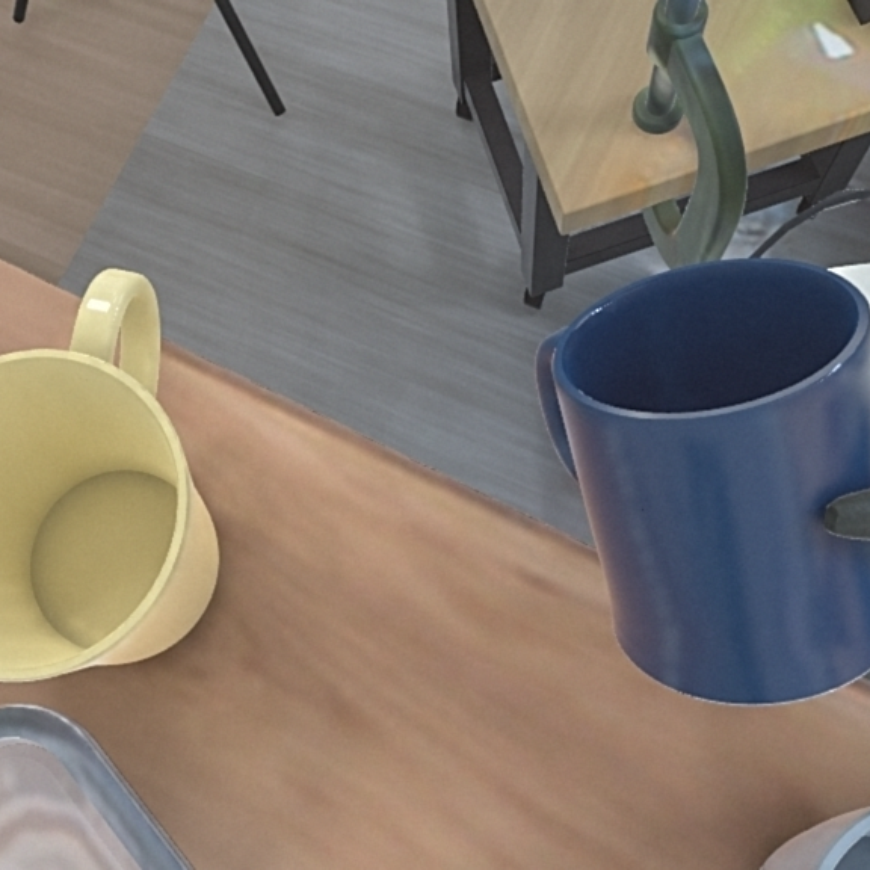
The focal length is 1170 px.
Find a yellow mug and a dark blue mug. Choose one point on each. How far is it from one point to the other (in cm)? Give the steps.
Yellow mug: at (52, 482), depth ≈ 47.0 cm
Dark blue mug: at (680, 440), depth ≈ 28.4 cm
Difference across the image ≈ 18.9 cm
Depth difference = 47.0 - 28.4 = 18.6 cm
Straight-line distance = √(difference across the image² + depth difference²) = √(18.9² + 18.6²) = 26.5 cm
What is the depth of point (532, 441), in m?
1.395
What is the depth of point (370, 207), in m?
1.517
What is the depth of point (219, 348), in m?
1.502
